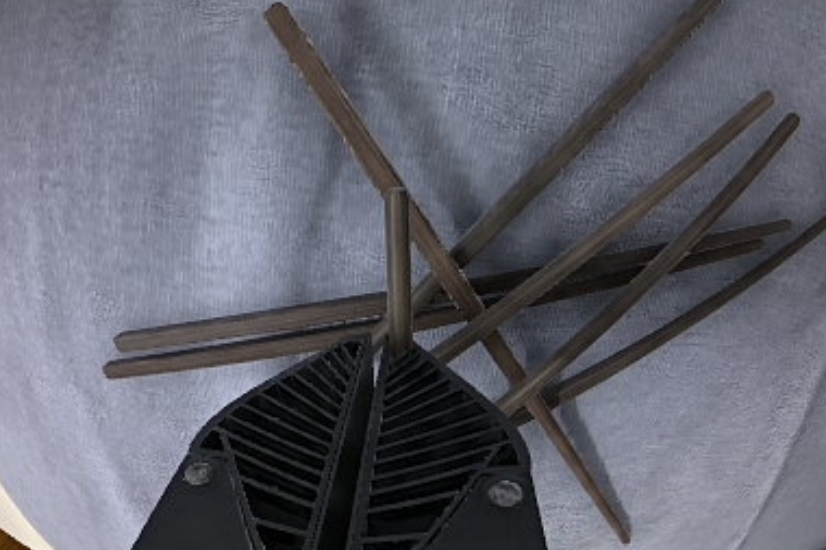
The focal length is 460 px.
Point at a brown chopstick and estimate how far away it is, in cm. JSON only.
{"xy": [396, 198], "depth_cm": 8.2}
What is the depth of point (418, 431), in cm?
7.1
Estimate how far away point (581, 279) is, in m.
0.137
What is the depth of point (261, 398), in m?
0.076
